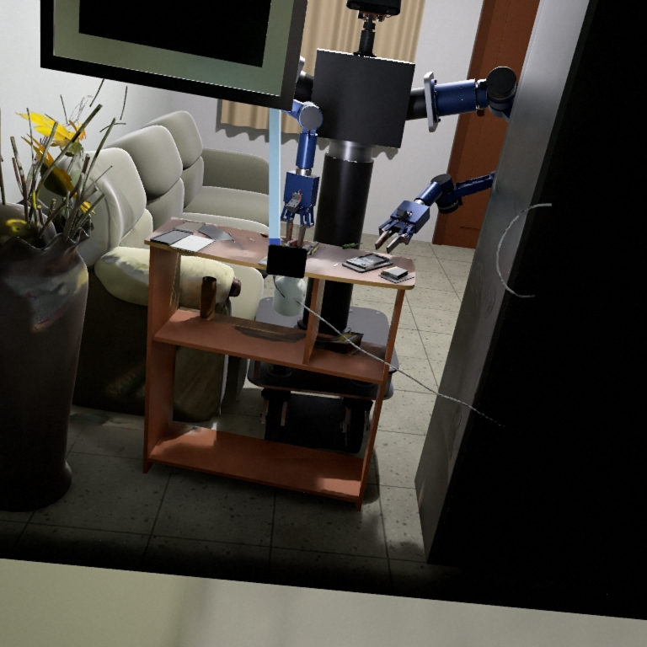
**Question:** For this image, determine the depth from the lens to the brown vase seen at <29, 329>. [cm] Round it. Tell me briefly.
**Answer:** Roughly 157 cm.

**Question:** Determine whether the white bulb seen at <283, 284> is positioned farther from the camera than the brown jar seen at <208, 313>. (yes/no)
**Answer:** no

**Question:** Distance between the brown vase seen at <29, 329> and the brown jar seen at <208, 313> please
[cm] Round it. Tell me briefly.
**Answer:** It comes to 56 cm.

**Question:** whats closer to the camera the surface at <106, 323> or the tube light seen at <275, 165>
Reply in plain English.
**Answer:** The tube light seen at <275, 165>, by the look of it.

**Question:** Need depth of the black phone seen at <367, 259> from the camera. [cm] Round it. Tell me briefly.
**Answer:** I'd say 180 cm.

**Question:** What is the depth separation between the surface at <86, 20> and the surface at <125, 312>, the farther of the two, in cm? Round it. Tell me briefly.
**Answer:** By about 89 cm.

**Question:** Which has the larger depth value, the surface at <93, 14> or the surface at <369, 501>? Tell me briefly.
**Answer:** The surface at <369, 501> lies farther out.

